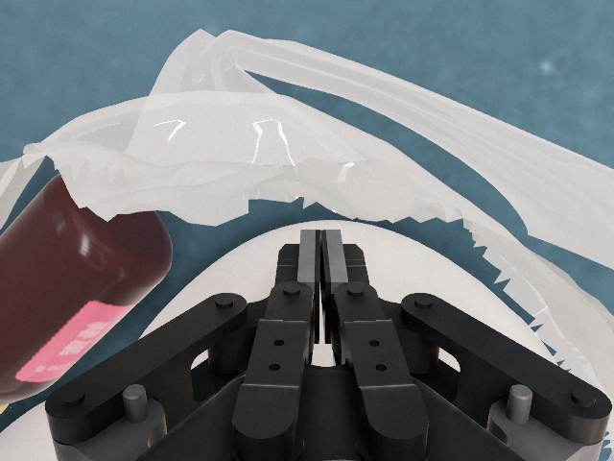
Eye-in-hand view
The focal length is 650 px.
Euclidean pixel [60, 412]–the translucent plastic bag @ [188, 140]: 110 millimeters
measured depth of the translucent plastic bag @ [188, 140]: 223 millimeters
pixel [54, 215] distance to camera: 226 millimeters
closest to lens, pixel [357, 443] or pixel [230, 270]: pixel [357, 443]
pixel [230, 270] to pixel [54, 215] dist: 78 millimeters
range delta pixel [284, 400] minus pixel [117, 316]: -118 millimeters
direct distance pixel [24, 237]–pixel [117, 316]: 45 millimeters
